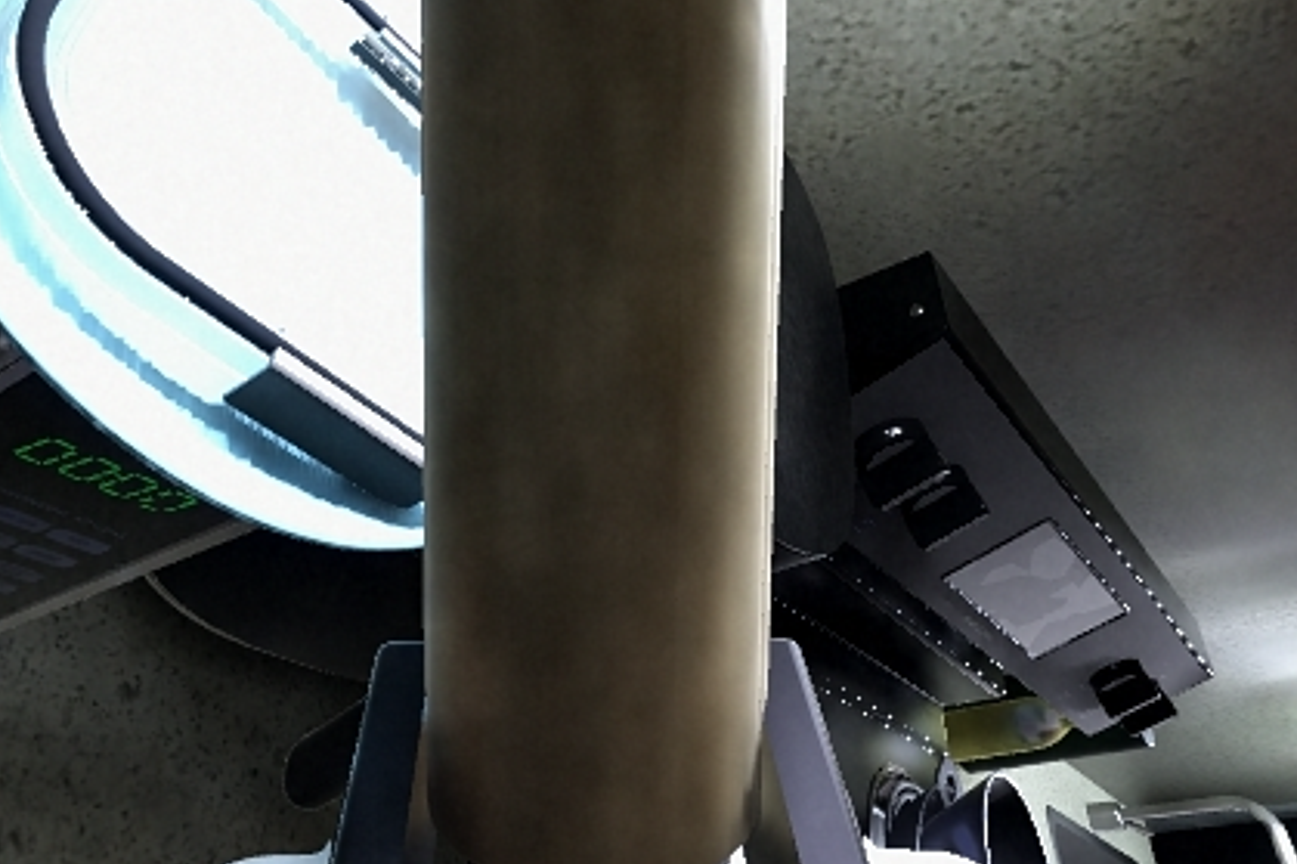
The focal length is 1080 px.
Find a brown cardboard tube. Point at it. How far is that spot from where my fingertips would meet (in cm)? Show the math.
Where the fingertips would meet: at (587, 697), depth ≈ 12.6 cm
Brown cardboard tube: at (589, 379), depth ≈ 9.0 cm
Ahead = object depth - fingertip depth = 9.0 - 12.6 = -3.6 cm
Right of the fingertips ≈ -0.1 cm
Down from the fingertips ≈ -3.6 cm
Total distance = √(ahead² + right² + down²) = √((-3.6)² + (-0.1)² + (-3.6)²) = 5.1 cm
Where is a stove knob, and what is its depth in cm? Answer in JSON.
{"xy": [893, 462], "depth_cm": 66.8}
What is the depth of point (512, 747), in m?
0.095
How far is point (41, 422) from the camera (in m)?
0.251
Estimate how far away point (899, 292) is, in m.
0.649
